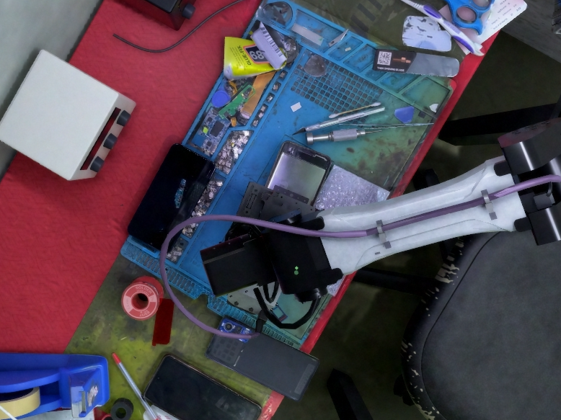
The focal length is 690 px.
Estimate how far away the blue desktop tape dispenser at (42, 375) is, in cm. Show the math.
True span ≈ 8.8 cm
Edges: (42, 413), (43, 353)
Span in the image = √((43 - 42)² + (413 - 353)²) = 60 px
Depth = focal length × true span / span in the image = 690 × 8.8 / 60 = 101.2 cm
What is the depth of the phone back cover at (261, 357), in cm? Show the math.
True span ≈ 7.2 cm
Edges: (251, 379), (272, 336)
Span in the image = √((272 - 251)² + (379 - 336)²) = 48 px
Depth = focal length × true span / span in the image = 690 × 7.2 / 48 = 103.5 cm
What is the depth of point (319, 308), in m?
0.999
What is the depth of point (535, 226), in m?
0.592
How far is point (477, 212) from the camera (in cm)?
61.1
